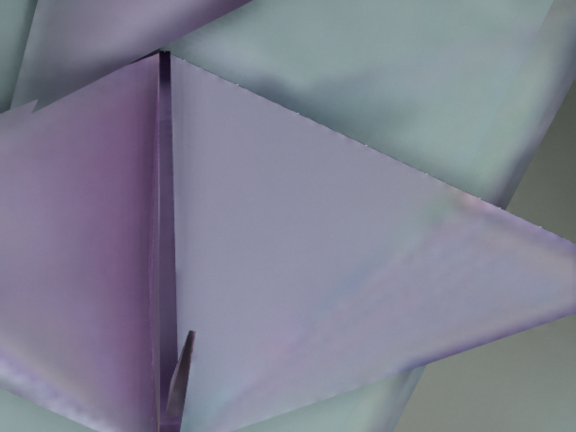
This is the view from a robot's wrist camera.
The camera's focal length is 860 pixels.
In the end effector's frame, where vertically is the spot at pixel (415, 88) compared with the gripper's line of pointing?
1.6 centimeters up

Is the spot at pixel (409, 124) less than 10 centimeters away from the gripper tips or not? Write 1 for yes and 0 for no.
1

How far ahead of the fingertips, along the approach axis, is the spot at pixel (415, 88)?
6.6 centimeters

